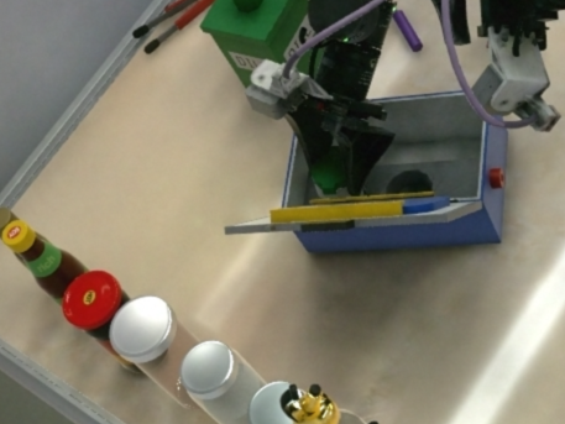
### What's the depth to the point at column 203, row 330 in feet?
4.6 ft

### Say the depth of the point at column 63, row 422. I need it in feet.
7.7 ft

### How much deeper does the point at column 127, row 417 sit in the image than the point at column 198, row 387 in feet?
0.6 ft

### Tell me the distance from the viewpoint to the point at column 89, row 352. I need it in feet.
4.7 ft

### Could you work out the distance between the point at column 165, row 281 and the point at column 127, row 417 in feet?
0.6 ft

### i need the depth for the point at column 177, row 298
I need it in feet.
4.7 ft

### What depth would a depth sensor at the camera report for the point at column 165, row 281 in feet?
4.8 ft

